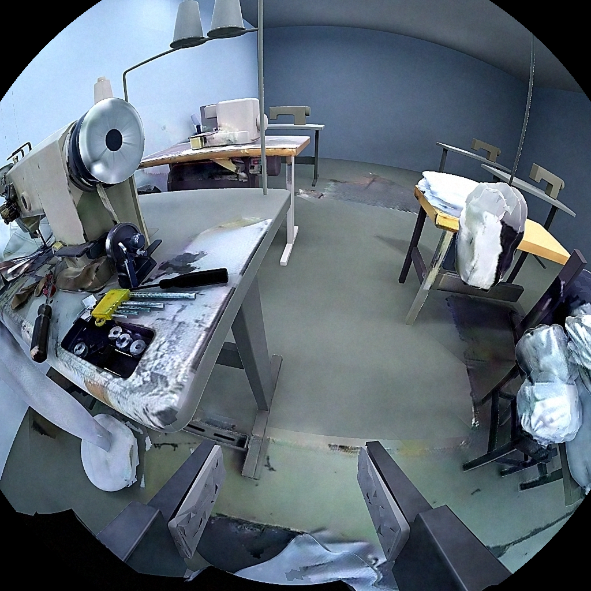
Of the pair the spot at pixel <266, 452> and the smooth white curved form at <85, 429>, the one farther out is the spot at pixel <266, 452>.
The camera is separated from the black screwdriver at <220, 273> by 11.6 inches.
The depth of the spot at pixel <215, 517> is 22.7 inches.
